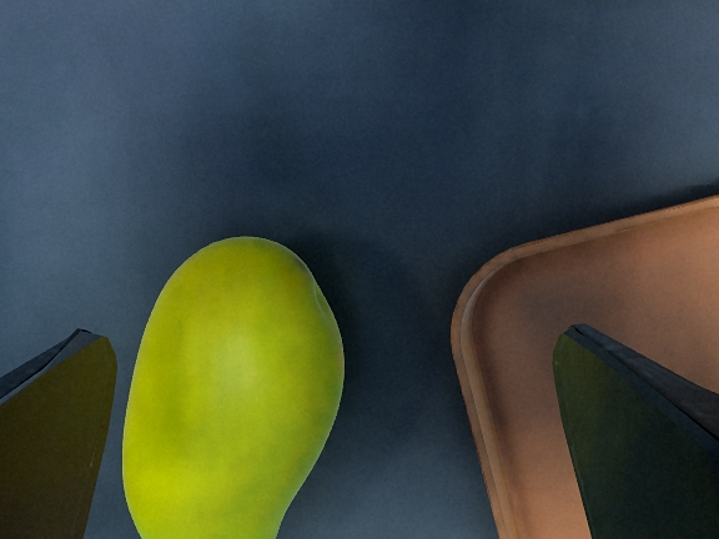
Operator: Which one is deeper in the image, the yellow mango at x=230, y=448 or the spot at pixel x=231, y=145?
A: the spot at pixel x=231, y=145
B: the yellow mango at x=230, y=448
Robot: A
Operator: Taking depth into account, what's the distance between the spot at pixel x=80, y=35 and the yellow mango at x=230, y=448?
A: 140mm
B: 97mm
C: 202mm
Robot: A
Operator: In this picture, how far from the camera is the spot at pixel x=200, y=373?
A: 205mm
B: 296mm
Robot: A
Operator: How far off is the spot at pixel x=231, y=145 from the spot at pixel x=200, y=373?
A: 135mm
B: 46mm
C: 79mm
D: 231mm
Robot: C
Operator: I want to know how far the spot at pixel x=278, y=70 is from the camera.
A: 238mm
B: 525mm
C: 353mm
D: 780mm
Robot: A
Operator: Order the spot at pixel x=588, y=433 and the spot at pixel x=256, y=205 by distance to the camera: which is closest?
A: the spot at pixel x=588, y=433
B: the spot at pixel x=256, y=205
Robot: A
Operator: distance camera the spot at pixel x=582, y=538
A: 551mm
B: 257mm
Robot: B
